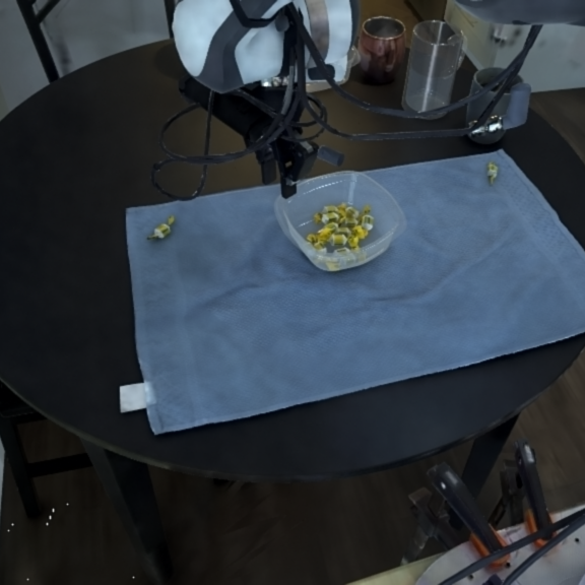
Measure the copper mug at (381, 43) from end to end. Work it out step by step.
Actual size ≈ 12.7 cm
Opposite edges: (376, 82), (385, 17)
Apparent size = √((385 − 376)² + (82 − 17)²) = 66 px
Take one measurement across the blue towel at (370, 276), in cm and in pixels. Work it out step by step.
Actual size ≈ 66.5 cm
Opposite edges: (135, 323), (572, 236)
Apparent size = √((572 − 135)² + (323 − 236)²) = 446 px
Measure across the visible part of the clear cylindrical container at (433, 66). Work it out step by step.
Actual size ≈ 8.7 cm
Opposite edges: (408, 63), (456, 70)
Apparent size = √((456 − 408)² + (70 − 63)²) = 49 px
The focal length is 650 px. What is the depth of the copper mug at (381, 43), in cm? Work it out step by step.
Distance = focal length × actual size / apparent size = 650 × 12.7 / 66 = 125.1 cm
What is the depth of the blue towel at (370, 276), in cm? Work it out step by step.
Distance = focal length × actual size / apparent size = 650 × 66.5 / 446 = 96.9 cm
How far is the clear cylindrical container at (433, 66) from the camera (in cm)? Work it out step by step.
Distance = focal length × actual size / apparent size = 650 × 8.7 / 49 = 115.4 cm
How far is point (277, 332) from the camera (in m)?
0.86
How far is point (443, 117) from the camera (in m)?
1.22
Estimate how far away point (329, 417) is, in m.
0.78
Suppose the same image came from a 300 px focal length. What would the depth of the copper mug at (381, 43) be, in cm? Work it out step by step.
Distance = focal length × actual size / apparent size = 300 × 12.7 / 66 = 57.7 cm
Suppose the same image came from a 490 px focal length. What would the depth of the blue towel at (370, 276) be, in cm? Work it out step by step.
Distance = focal length × actual size / apparent size = 490 × 66.5 / 446 = 73.1 cm
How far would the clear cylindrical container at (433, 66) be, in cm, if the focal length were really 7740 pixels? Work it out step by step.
Distance = focal length × actual size / apparent size = 7740 × 8.7 / 49 = 1374.2 cm
